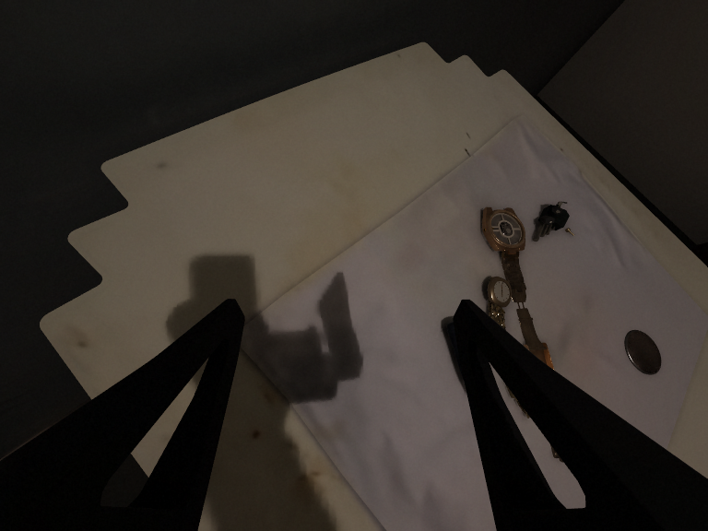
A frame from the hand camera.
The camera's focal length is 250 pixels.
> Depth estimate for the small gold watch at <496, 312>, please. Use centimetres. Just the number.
27.2
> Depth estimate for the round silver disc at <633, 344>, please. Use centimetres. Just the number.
30.3
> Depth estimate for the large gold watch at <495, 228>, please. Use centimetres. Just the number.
30.9
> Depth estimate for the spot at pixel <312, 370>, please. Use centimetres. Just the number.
22.6
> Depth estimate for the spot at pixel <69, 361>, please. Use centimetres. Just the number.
19.7
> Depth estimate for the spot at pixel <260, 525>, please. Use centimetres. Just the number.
18.9
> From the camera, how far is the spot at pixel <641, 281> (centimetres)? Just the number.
34.1
